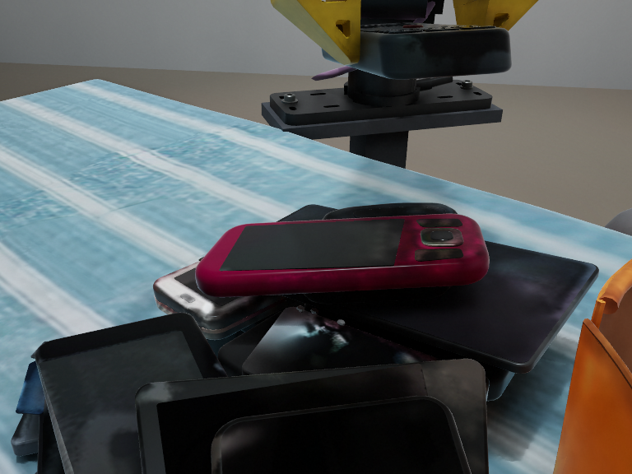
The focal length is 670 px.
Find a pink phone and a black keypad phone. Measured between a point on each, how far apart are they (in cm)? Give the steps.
Pink phone: pixel (336, 242), depth: about 27.1 cm
Black keypad phone: pixel (420, 56), depth: about 20.9 cm
Difference in the image plane: about 6.3 cm
Depth difference = 27.1 - 20.9 = 6.2 cm
Distance = sqrt(difference in the image plane^2 + depth difference^2) = sqrt(6.3^2 + 6.2^2) = 8.8 cm
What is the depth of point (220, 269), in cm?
25.8
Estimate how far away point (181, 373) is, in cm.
24.3
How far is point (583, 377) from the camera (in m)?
0.172
